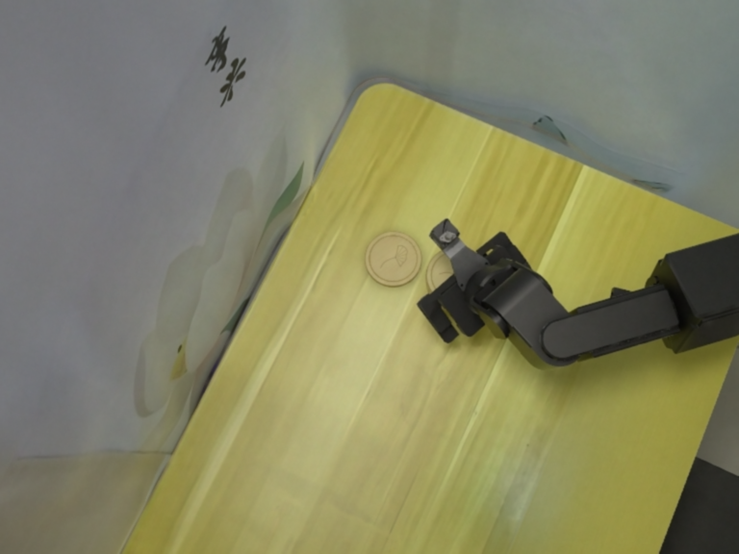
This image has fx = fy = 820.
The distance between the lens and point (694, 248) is 88.5 centimetres.
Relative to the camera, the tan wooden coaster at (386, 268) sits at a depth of 110.5 centimetres.
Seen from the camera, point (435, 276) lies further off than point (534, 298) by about 17.0 centimetres.
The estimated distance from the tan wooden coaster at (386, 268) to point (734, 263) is 43.1 centimetres.
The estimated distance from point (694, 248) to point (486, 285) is 22.5 centimetres.
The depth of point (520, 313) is 88.8 centimetres.
